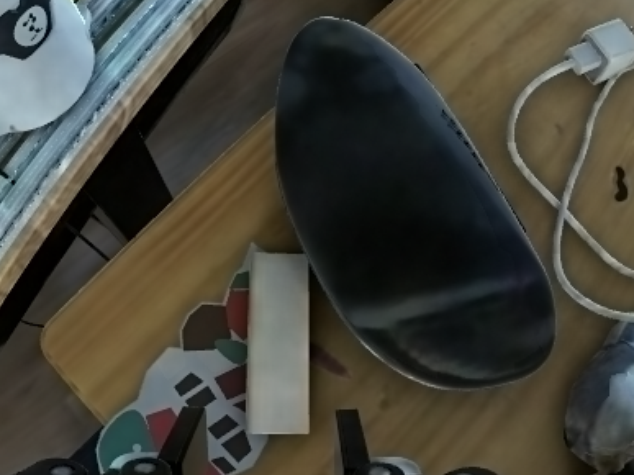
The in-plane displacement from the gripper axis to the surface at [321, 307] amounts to 18 millimetres right and 21 millimetres up.
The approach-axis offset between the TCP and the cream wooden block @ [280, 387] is 56 millimetres.
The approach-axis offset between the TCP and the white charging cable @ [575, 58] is 118 millimetres.
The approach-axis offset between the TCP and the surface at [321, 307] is 85 millimetres.
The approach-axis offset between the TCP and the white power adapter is 116 millimetres.
